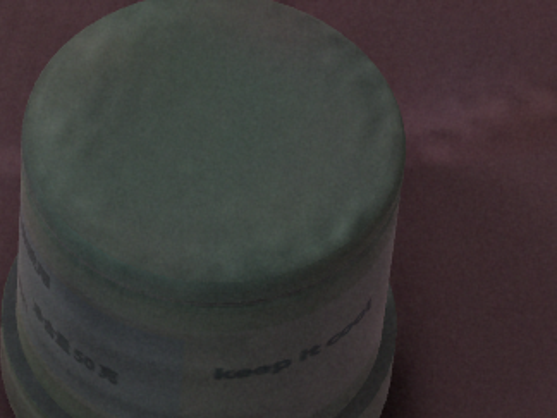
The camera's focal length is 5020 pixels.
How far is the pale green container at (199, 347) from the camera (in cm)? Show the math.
True span ≈ 5.3 cm
Opposite edges: (0, 332), (391, 363)
Span in pixels = √((391 − 0)² + (363 − 332)²) = 392 px
Depth = focal length × true span / span in pixels = 5020 × 5.3 / 392 = 67.9 cm
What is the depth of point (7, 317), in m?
0.676
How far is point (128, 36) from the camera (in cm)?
65.5
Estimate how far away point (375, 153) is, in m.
0.643
